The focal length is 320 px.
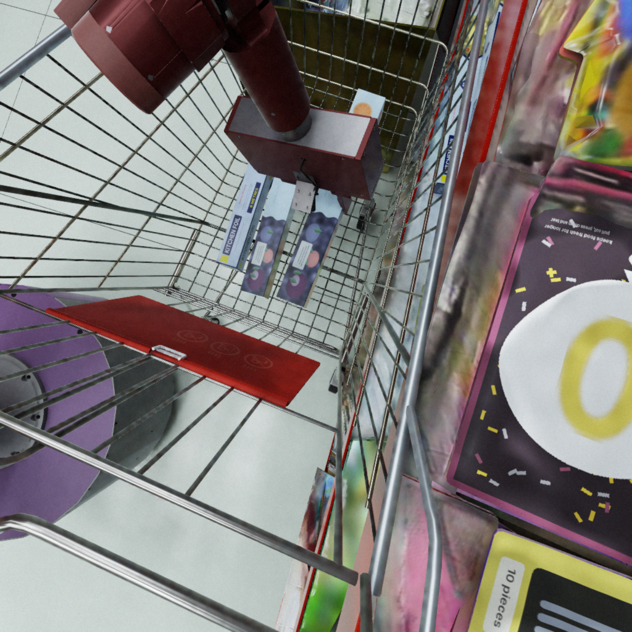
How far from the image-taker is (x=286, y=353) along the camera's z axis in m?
0.448

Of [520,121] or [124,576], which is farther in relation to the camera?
[520,121]

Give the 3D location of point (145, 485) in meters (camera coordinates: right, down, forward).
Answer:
(-0.089, 0.089, 0.169)

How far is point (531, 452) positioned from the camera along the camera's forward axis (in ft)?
0.612

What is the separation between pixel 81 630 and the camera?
0.966 metres

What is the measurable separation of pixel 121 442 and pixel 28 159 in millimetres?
1000

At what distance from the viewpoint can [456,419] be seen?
20.7 centimetres

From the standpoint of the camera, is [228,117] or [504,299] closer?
[504,299]

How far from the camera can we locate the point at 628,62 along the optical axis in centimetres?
19.4

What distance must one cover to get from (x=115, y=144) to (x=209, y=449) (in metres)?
1.016

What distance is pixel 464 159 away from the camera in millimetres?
304

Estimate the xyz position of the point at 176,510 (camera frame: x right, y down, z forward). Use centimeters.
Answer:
(-42.0, 58.3, 97.0)

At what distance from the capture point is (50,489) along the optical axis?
0.690m

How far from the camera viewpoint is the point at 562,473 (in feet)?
0.602

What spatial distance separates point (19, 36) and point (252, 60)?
4.870ft

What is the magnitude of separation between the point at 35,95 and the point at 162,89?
133.0 cm

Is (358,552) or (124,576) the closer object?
(124,576)
